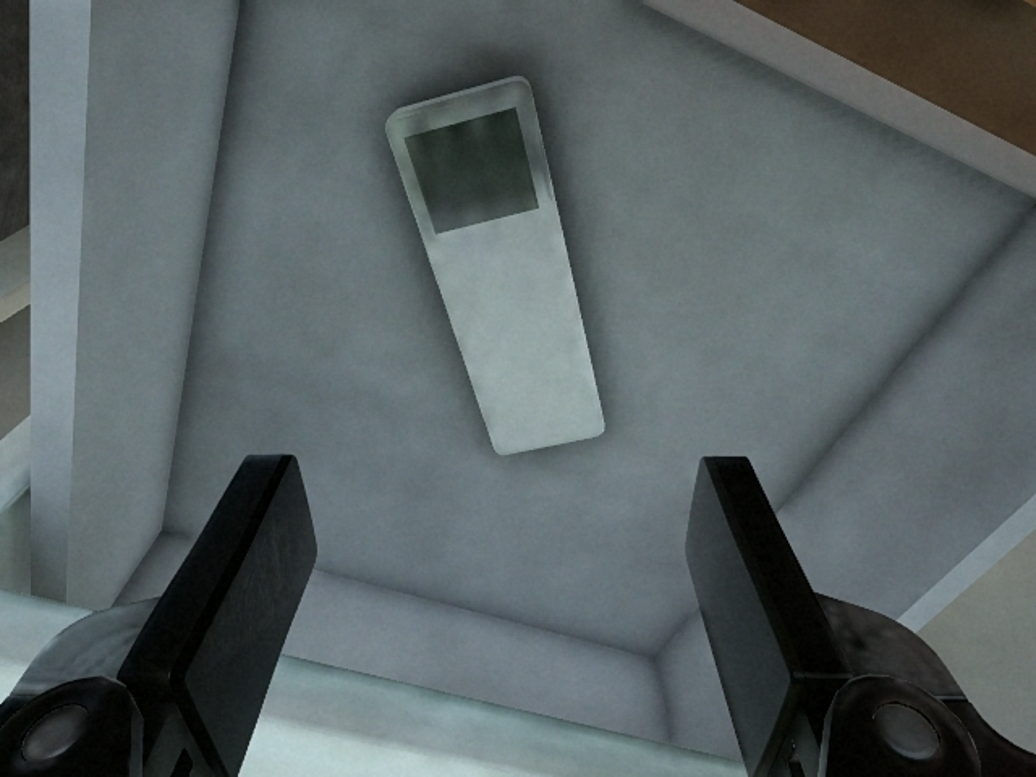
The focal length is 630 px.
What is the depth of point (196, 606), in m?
0.07
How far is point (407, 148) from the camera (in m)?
0.17
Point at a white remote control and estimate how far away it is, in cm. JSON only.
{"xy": [473, 232], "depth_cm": 18.7}
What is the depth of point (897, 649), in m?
0.07
